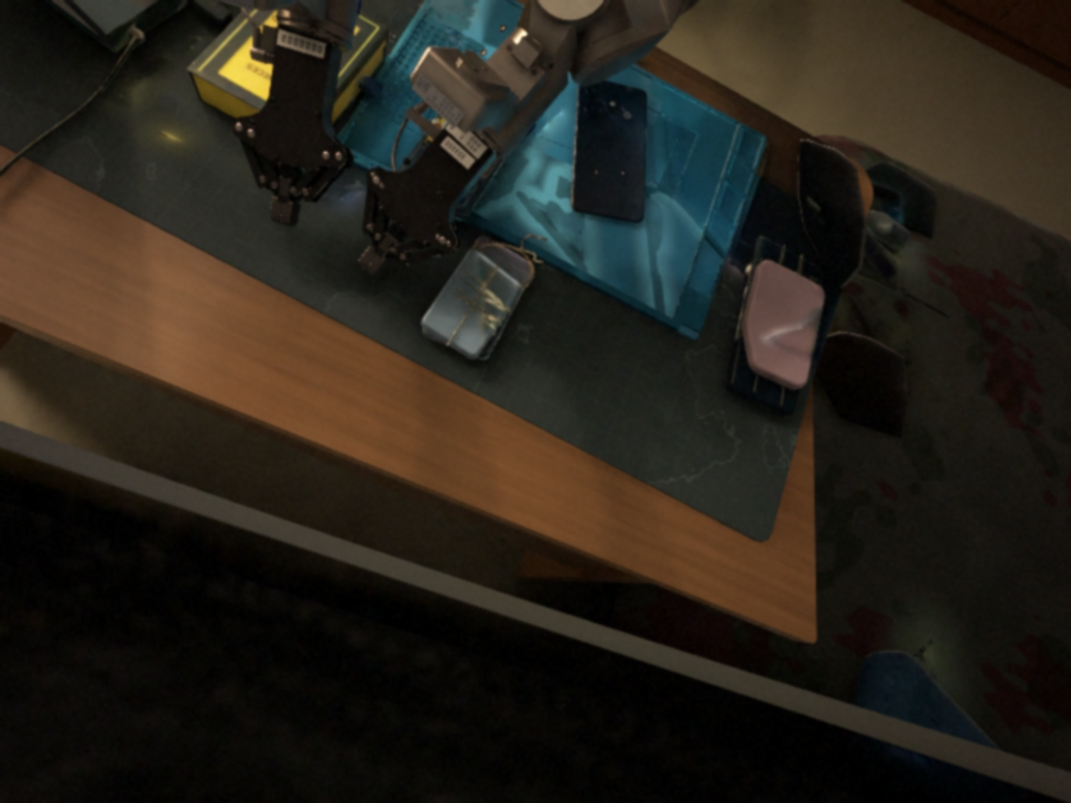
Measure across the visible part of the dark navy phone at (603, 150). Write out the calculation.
Physical size: about 7.9 cm
Opposite edges: (574, 149), (645, 153)
Apparent size = sqrt((645 - 574)^2 + (153 - 149)^2) = 71 px
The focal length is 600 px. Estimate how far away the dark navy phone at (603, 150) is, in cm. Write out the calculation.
Depth = focal length * physical size / apparent size = 600 * 7.9 / 71 = 66.8 cm
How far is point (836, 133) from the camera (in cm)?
187.7
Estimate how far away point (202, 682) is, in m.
0.320
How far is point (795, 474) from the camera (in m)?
0.592
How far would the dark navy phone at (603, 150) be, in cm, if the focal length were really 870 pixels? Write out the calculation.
Depth = focal length * physical size / apparent size = 870 * 7.9 / 71 = 96.8 cm
